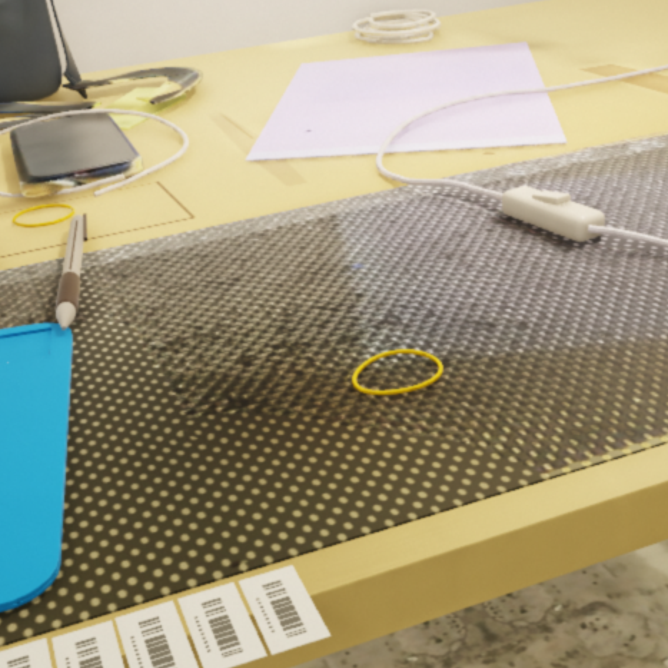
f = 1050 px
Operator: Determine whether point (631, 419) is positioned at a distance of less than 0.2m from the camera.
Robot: no
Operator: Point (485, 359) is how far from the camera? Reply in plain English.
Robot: The depth is 0.438m.
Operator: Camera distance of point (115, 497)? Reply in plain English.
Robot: Maybe 0.369m.
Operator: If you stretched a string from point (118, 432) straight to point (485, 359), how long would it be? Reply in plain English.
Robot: Somewhere around 0.152m.
